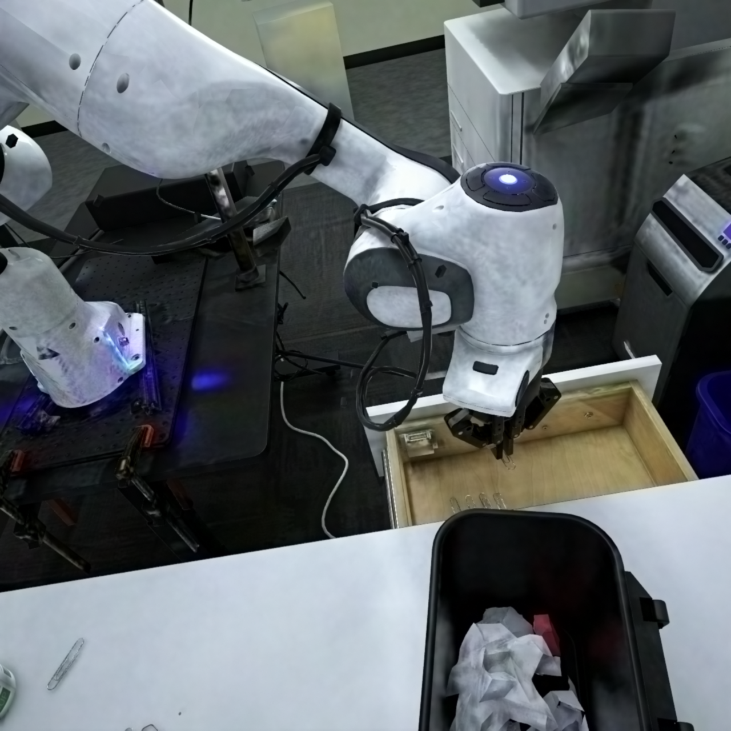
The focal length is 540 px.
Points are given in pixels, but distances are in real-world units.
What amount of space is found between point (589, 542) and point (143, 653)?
43.6 centimetres

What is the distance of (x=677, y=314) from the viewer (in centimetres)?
131.7

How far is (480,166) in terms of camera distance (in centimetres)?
40.9

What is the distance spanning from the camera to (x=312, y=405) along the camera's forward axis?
1886 millimetres

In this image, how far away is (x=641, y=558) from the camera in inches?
20.08

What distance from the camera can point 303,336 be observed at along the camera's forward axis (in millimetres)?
2158

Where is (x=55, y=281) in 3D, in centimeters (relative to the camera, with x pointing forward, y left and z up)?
(76.7, 44.4, 12.1)

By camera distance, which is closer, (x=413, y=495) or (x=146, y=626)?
(x=146, y=626)

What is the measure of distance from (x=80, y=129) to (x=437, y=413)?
54.9 cm

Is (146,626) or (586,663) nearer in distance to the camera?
(586,663)

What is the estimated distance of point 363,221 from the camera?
17.28 inches

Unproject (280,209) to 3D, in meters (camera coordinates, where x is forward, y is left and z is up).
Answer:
(1.299, 0.207, 0.378)

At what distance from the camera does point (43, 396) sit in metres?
0.91

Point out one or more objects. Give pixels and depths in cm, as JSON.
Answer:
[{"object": "crumpled paper", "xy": [501, 676], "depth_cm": 38.4}]

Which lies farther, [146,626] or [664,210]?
[664,210]

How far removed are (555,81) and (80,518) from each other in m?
1.88

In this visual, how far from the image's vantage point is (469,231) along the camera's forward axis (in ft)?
1.28

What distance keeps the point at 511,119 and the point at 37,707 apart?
160.5 cm
